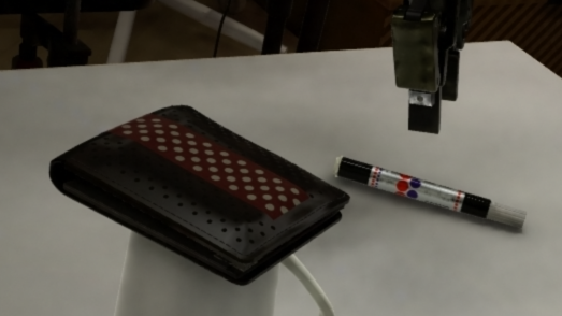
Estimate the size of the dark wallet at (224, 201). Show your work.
Real size ≈ 10.7 cm
Edge pixels: (97, 135), (306, 244)
Size in pixels = √((306 - 97)² + (244 - 135)²) = 236 px
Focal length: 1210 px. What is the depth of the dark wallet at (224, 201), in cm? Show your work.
Distance = focal length · real size / size in pixels = 1210 · 10.7 / 236 = 54.9 cm
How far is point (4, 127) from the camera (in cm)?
83.5
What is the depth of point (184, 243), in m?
0.534
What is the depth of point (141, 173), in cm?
54.0
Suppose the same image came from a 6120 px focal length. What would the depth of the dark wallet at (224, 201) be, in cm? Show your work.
Distance = focal length · real size / size in pixels = 6120 · 10.7 / 236 = 277.5 cm
